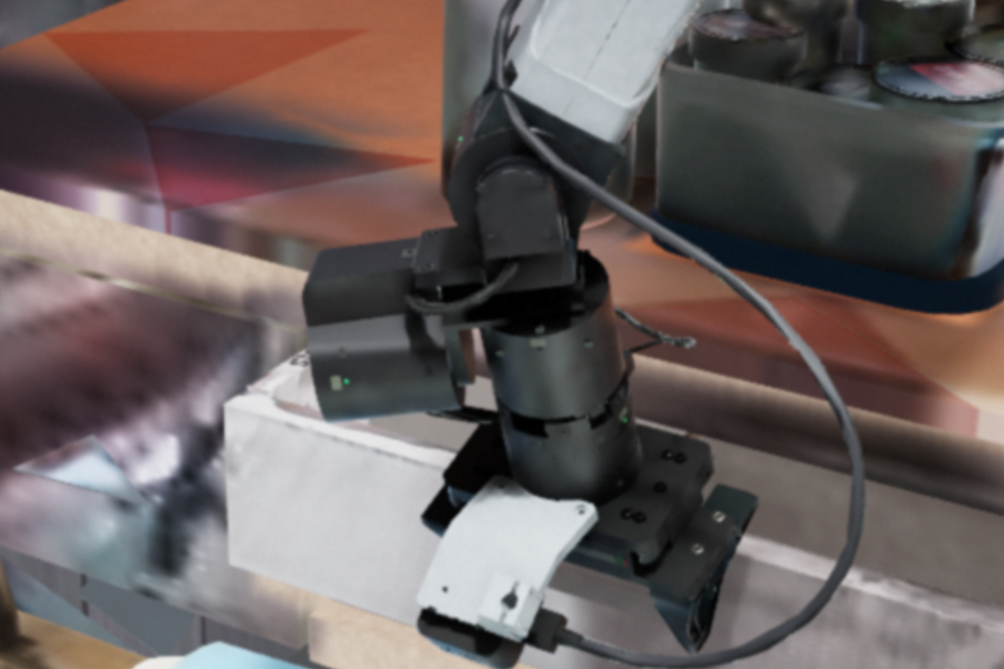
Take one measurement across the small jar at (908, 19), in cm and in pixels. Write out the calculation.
Real span ≈ 5.6 cm
Edges: (858, 19), (973, 19)
Apparent span = 973 − 858 = 115 px
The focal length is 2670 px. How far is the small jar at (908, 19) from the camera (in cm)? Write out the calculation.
Distance = focal length × real span / apparent span = 2670 × 5.6 / 115 = 130.0 cm
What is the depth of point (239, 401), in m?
1.37
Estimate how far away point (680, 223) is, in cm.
135.6
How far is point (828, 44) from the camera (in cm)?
135.4
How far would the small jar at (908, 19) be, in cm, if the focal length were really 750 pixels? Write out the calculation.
Distance = focal length × real span / apparent span = 750 × 5.6 / 115 = 36.5 cm
